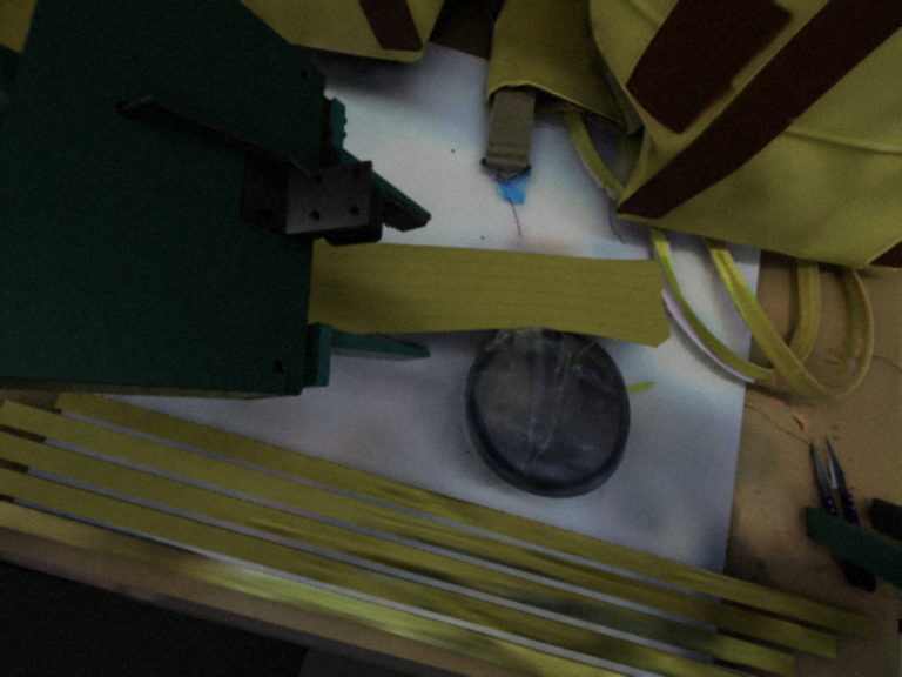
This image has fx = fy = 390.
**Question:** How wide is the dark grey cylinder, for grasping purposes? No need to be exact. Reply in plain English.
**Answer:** 10 centimeters wide.

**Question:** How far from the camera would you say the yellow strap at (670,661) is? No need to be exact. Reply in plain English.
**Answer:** It's 26 centimeters away.

